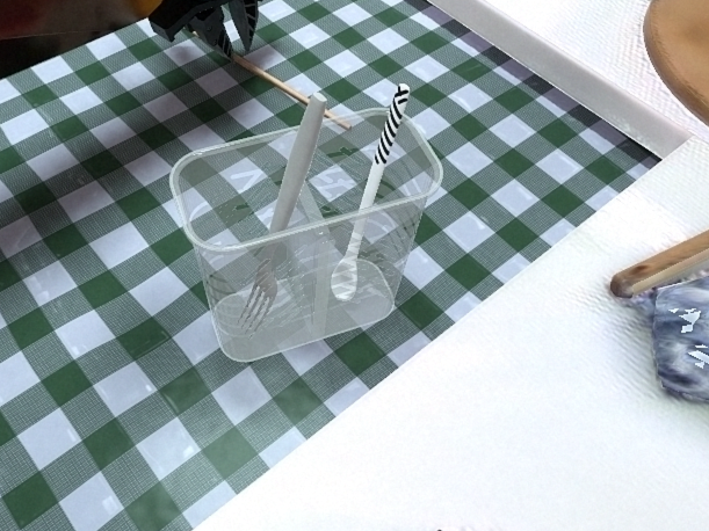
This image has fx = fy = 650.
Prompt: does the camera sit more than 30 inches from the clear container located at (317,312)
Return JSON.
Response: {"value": false}

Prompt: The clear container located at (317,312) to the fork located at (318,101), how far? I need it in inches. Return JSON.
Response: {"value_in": 6.2}

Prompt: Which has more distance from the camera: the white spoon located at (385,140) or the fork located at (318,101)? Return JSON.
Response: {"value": "white spoon"}

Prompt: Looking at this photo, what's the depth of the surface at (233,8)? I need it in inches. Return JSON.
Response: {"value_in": 24.4}

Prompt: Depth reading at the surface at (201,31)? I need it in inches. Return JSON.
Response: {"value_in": 23.5}

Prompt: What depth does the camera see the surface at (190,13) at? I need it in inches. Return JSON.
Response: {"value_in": 21.8}

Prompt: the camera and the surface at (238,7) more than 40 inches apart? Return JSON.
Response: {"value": false}

